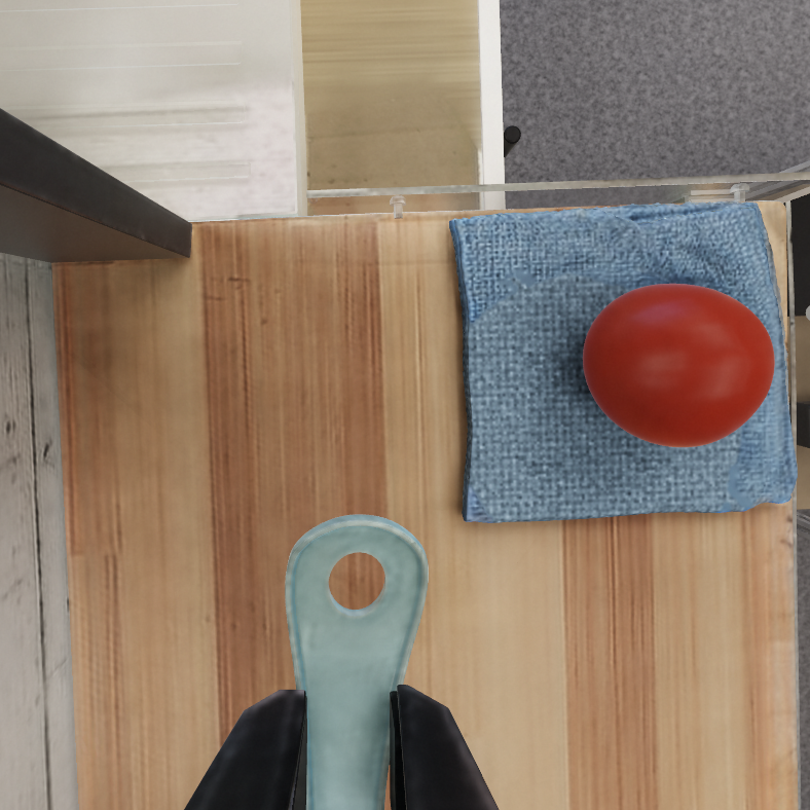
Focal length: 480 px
The left/right gap between the gripper fingers and the white cabinet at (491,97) measures 7 cm to the right.
Depth-wise, along the approach, the white cabinet lies in front of the fingers by 19 cm.
To be aimed dead at the white cabinet, I should move in my camera view up.
